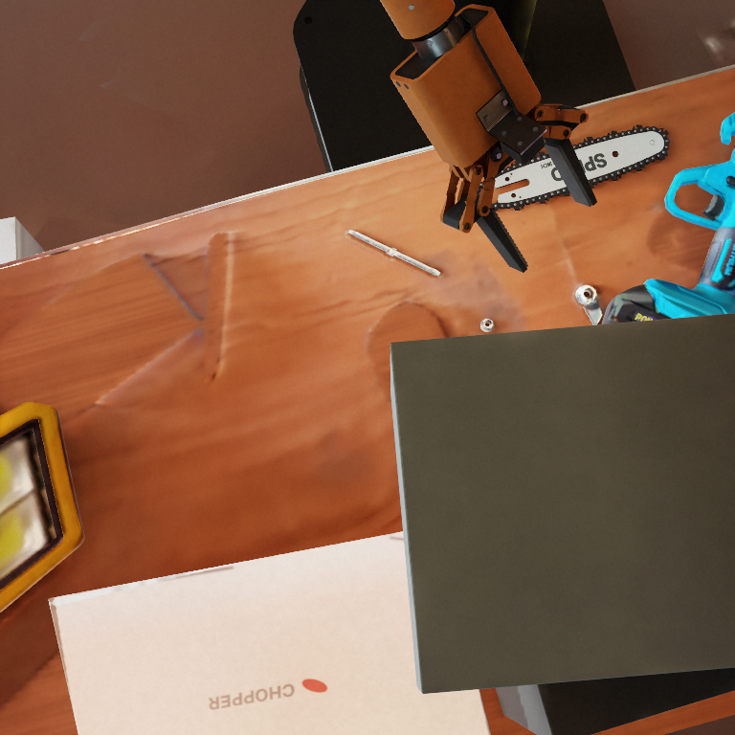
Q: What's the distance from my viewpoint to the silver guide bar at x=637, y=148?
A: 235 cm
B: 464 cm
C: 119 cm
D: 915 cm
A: C
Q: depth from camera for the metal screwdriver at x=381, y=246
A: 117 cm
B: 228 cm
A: A
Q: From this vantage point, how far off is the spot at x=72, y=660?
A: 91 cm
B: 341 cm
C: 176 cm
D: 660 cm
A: A
